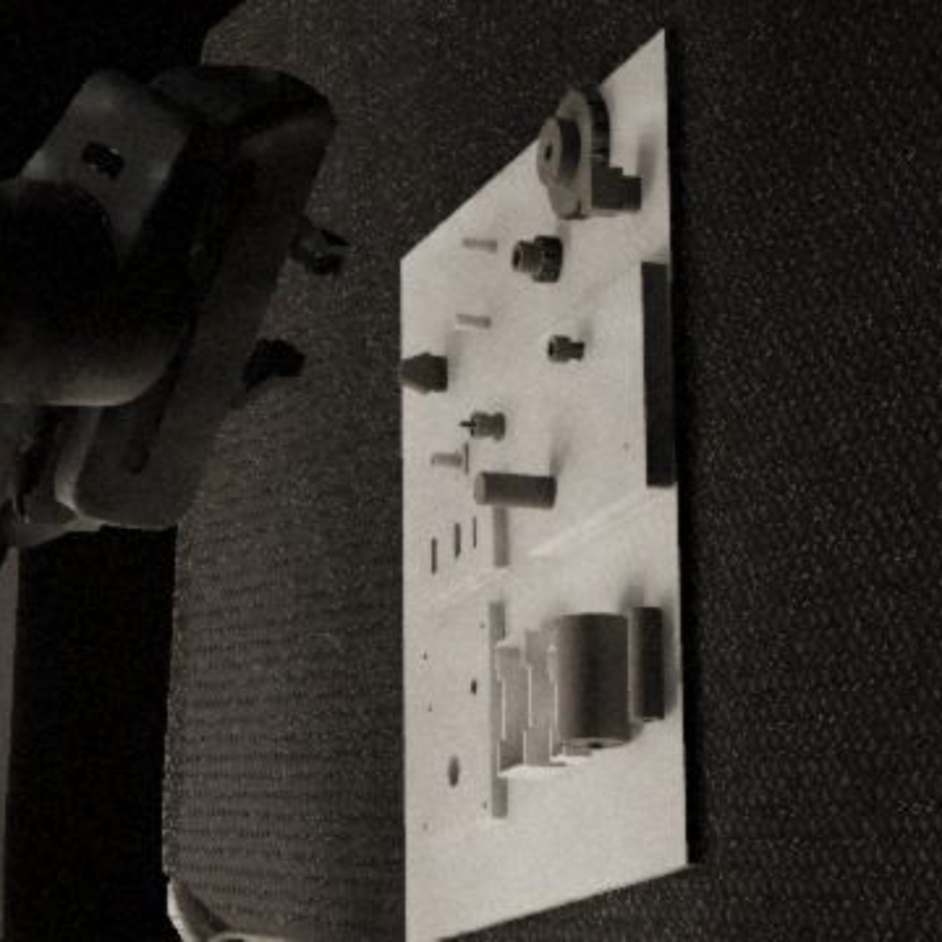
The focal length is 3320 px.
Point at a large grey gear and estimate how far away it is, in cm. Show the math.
Pixel: (558, 150)
Edges: (574, 88), (574, 219)
Apparent span = 219 - 88 = 131 px
True span ≈ 6.4 cm
Distance from the camera = focal length · true span / apparent span = 3320 · 6.4 / 131 = 162.2 cm
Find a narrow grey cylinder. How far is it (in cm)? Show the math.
Pixel: (647, 697)
Edges: (646, 607), (646, 721)
Apparent span = 721 - 607 = 114 px
True span ≈ 5.1 cm
Distance from the camera = focal length · true span / apparent span = 3320 · 5.1 / 114 = 148.5 cm
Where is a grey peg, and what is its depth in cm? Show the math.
Pixel: (542, 490)
Edges: (473, 487), (557, 493)
Apparent span = √((557 - 473)² + (493 - 487)²) = 84 px
True span ≈ 4.0 cm
Distance from the camera = focal length · true span / apparent span = 3320 · 4.0 / 84 = 158.1 cm
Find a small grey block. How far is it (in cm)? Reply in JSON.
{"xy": [610, 192], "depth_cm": 152.6}
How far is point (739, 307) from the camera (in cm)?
143.9
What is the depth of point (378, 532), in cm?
189.3
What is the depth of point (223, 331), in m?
1.38
